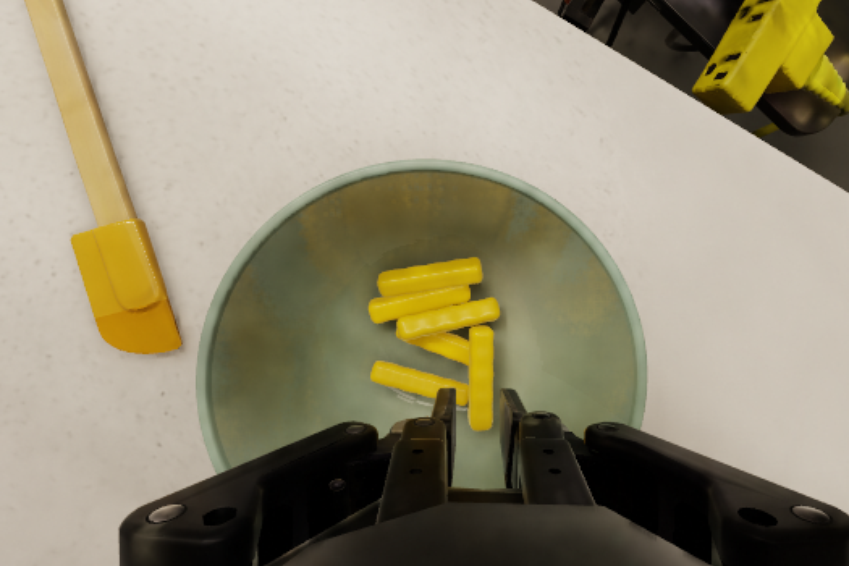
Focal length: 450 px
[INFO] planar end effector move to the yellow spatula seen at <112, 248> (millimeters): left 184, up 64
[INFO] Euclidean distance to the spot at <136, 290> from fingertips (millimeters): 190
[INFO] the yellow toy fries seen at <400, 379> sideways correction (millimeters): left 39
[INFO] sideways and up-down gripper shift to the spot at <498, 241> (millimeters): right 11, up 67
